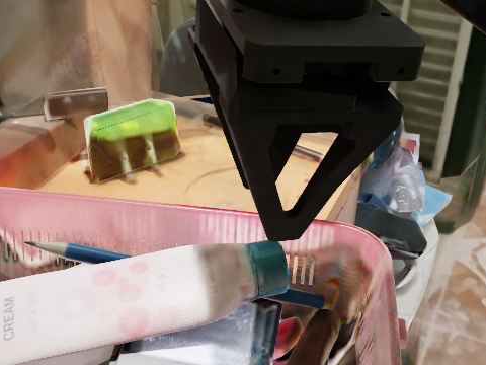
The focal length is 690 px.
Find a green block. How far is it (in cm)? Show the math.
Position in the image: (138, 135)
Endpoints: (87, 151), (176, 125)
Span in the image = sqrt((176 - 87)^2 + (151 - 125)^2) = 93 px
Actual span ≈ 6.8 cm
Depth = focal length * actual span / span in the image = 690 * 6.8 / 93 = 50.5 cm
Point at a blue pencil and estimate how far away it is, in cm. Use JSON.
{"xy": [92, 256], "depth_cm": 32.6}
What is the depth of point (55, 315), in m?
0.29
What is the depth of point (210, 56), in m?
0.27
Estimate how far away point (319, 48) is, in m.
0.22
